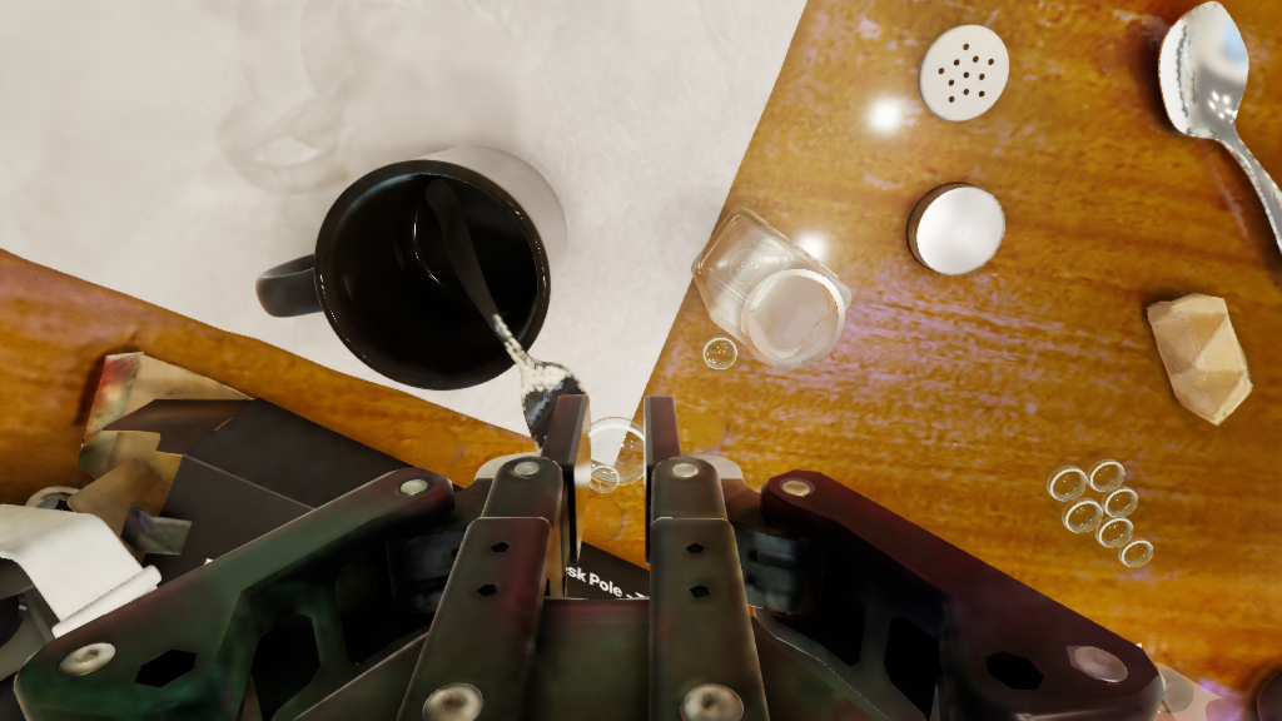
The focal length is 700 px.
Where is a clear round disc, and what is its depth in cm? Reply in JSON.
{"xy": [625, 447], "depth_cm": 16.4}
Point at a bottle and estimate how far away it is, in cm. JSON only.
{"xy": [763, 313], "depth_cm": 33.8}
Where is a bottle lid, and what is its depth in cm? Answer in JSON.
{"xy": [953, 239], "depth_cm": 33.3}
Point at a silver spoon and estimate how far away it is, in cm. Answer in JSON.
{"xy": [1213, 95], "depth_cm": 32.4}
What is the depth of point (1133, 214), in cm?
34.5
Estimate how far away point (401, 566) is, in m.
0.117
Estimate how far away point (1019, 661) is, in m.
0.081
